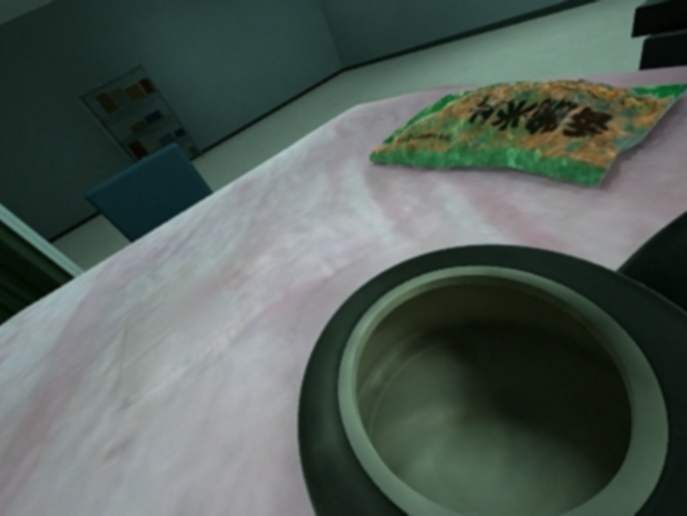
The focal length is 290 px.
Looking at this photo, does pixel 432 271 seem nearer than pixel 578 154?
Yes

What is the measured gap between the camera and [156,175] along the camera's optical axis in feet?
3.760

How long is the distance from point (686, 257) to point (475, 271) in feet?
0.136

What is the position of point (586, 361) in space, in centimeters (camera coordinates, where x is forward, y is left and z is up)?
(10.0, -8.0, -3.4)

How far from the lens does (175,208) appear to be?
1.223 m

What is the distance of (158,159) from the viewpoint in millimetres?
1129

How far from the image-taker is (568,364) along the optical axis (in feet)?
0.336

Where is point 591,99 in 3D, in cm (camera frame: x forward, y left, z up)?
(18.3, -14.8, 9.5)

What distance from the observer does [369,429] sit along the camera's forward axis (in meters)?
0.110

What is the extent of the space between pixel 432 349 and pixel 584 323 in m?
0.067

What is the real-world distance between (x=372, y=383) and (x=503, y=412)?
0.153ft

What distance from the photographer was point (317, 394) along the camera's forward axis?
73mm

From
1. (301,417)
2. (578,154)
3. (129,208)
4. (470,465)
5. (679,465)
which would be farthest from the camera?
(129,208)

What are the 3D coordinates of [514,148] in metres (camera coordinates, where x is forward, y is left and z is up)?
(0.202, -0.114, 0.074)

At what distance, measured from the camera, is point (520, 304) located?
0.105 meters

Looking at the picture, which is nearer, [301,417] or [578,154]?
[301,417]

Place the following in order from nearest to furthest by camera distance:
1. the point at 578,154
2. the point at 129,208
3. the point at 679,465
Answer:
the point at 679,465, the point at 578,154, the point at 129,208

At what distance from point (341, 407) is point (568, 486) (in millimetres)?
69

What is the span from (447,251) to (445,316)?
0.135ft

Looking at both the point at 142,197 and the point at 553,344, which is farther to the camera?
the point at 142,197

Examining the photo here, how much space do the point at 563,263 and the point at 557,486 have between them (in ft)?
0.204

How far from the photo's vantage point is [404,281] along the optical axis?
91mm

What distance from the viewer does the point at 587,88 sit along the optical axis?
195mm
